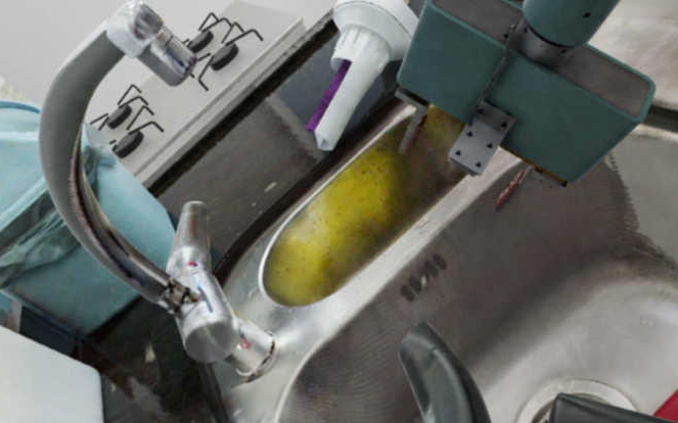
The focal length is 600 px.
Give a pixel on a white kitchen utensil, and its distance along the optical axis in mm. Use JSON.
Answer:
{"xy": [370, 10], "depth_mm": 708}

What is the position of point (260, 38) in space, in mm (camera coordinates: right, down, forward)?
(-157, -346, 1207)

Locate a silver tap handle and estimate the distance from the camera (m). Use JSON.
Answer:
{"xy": [188, 257], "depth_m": 0.597}

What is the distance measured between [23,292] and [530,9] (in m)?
0.64

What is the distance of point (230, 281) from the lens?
70.7cm

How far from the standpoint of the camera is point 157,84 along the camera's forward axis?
1.49 meters

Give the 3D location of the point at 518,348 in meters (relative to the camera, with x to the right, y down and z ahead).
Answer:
(0.183, 0.140, 0.614)

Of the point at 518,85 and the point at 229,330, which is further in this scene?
the point at 229,330

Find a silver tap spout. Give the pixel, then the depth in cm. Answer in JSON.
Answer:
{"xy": [159, 48], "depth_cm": 32.7}

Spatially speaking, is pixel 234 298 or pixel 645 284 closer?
pixel 645 284

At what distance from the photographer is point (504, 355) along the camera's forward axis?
61.6 cm

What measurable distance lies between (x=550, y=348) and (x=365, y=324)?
19.3cm

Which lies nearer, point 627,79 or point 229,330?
point 627,79

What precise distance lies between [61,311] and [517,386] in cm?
54.0

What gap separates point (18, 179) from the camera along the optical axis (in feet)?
2.16

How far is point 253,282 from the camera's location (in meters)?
0.68

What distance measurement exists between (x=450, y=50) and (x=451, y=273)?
0.797 ft

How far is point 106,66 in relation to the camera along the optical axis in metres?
0.34

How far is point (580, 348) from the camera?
1.940ft

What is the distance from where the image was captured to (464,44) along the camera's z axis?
0.39m
